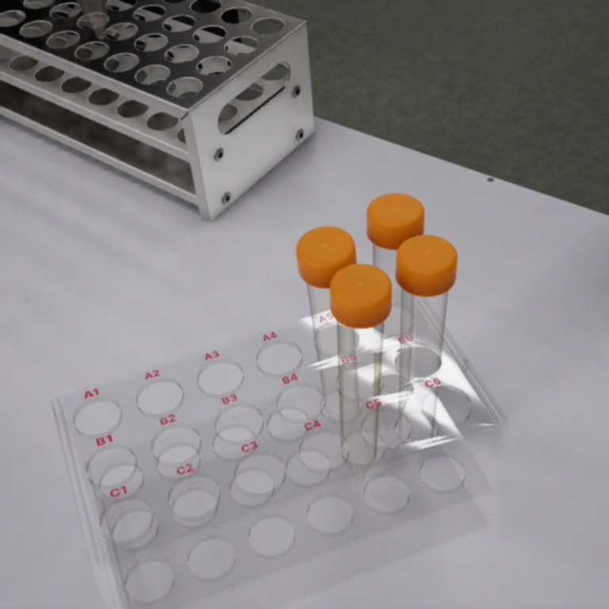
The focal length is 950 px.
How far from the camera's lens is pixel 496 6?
194.2 centimetres

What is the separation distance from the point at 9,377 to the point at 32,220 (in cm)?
11.9

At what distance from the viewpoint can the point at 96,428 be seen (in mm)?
439

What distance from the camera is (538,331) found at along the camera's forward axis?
0.460 meters

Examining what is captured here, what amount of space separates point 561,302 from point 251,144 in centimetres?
19.3

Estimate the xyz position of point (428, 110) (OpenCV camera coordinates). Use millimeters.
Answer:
(225, -351, 1714)

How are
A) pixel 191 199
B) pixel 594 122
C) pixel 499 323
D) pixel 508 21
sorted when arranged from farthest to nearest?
pixel 508 21
pixel 594 122
pixel 191 199
pixel 499 323

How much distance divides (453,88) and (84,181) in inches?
51.04

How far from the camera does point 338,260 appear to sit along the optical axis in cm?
32.4

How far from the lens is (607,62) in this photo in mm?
1781

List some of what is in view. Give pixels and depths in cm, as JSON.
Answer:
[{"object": "clear plastic tube rack", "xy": [381, 506], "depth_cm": 39.4}, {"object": "silver metal tube rack", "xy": [160, 136], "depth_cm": 51.7}]

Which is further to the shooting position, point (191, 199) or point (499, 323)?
point (191, 199)

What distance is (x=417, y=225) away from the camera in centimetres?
33.7

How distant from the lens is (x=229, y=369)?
458 mm

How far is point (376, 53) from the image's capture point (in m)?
1.854

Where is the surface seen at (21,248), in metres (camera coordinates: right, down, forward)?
(-0.159, -0.031, 0.531)

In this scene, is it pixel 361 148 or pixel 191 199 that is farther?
pixel 361 148

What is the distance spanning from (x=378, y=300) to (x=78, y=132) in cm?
33.1
